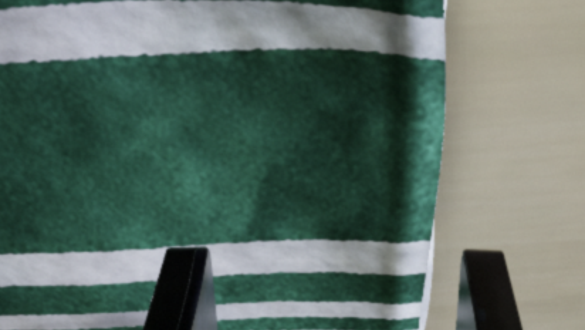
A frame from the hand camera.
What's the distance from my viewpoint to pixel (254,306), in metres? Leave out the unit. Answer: 0.230
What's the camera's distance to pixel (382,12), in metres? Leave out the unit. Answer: 0.163
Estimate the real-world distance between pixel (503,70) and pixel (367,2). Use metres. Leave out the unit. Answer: 0.037
